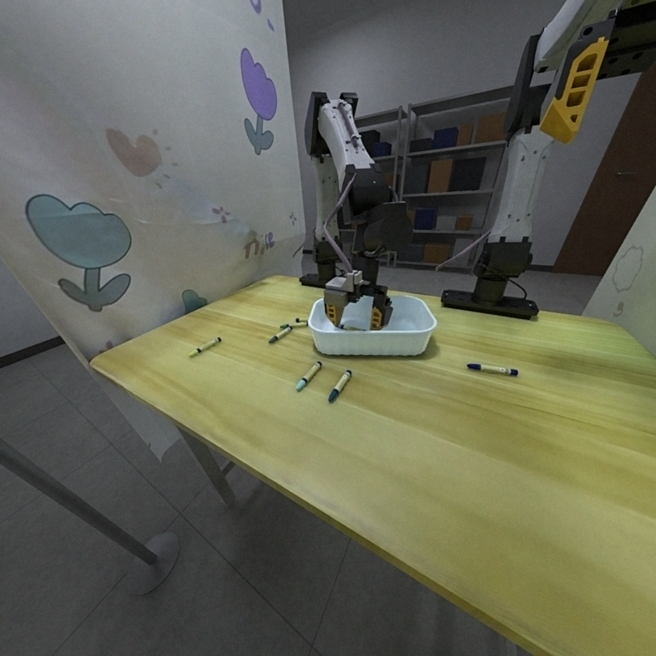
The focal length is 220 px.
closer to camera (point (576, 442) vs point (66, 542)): point (576, 442)
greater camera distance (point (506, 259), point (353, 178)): point (506, 259)
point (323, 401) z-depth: 14 inches
